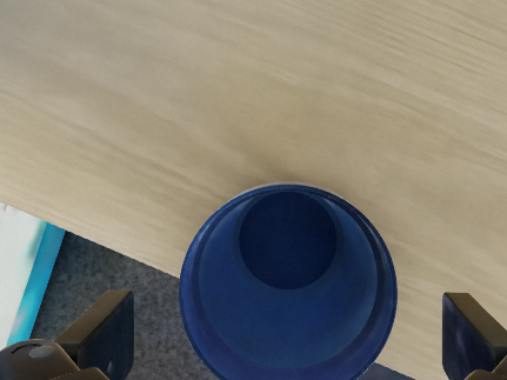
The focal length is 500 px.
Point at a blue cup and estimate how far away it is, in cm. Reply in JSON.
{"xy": [266, 288], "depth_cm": 25.3}
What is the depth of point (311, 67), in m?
0.257
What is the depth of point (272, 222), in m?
0.254
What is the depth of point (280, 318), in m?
0.229
